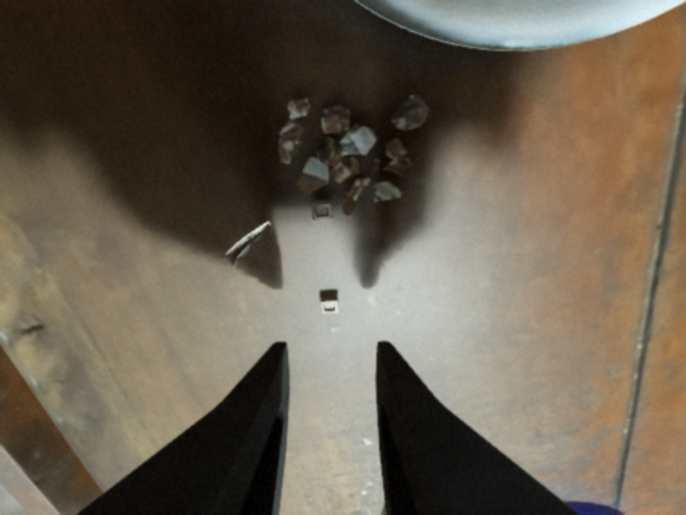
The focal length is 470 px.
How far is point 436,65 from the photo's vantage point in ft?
0.338

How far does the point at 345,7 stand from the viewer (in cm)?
9.7

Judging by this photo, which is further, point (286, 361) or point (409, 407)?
point (286, 361)

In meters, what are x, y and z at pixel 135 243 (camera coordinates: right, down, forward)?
(-0.055, -0.004, 0.125)

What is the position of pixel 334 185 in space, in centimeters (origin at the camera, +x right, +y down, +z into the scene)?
(-0.2, -1.8, 11.7)

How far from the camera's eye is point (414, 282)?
0.132 m

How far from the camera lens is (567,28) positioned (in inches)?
2.98

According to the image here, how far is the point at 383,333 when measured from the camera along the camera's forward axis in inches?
5.55

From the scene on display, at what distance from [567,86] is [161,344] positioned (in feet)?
0.420

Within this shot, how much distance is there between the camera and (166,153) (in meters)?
0.113

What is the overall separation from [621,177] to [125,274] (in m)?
0.131

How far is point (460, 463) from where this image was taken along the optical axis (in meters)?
0.063

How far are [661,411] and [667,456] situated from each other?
0.085 feet

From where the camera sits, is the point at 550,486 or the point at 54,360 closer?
the point at 54,360

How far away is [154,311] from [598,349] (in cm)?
13.3

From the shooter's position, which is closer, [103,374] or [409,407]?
[409,407]

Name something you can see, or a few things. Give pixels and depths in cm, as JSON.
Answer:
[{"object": "small angular fragment", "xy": [407, 116], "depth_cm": 10.6}]

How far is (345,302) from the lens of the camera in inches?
5.32
